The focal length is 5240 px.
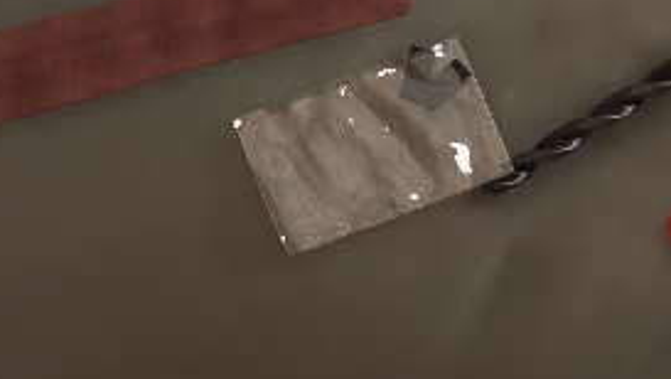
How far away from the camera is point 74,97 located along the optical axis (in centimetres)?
130.3

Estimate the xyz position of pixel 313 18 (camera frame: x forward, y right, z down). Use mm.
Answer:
(1311, -6, -43)

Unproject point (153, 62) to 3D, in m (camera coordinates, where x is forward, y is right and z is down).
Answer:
(1.307, -0.045, -0.032)

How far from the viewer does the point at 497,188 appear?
4.247 feet

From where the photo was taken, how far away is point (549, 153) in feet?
4.256

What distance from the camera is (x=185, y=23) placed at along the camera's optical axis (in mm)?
1309

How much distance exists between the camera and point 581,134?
4.270 ft

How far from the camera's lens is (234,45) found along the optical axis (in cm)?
130.9

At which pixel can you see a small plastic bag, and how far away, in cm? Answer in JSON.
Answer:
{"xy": [320, 173], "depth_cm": 129.1}

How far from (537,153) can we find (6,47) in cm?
13.5

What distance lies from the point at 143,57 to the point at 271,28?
1.29 inches

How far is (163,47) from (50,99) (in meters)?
0.031

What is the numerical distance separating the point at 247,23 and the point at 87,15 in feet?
0.131

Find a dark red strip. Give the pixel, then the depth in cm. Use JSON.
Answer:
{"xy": [11, 84], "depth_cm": 130.4}

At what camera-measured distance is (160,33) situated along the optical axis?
1.308 m

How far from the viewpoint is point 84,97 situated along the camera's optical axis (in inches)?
51.32
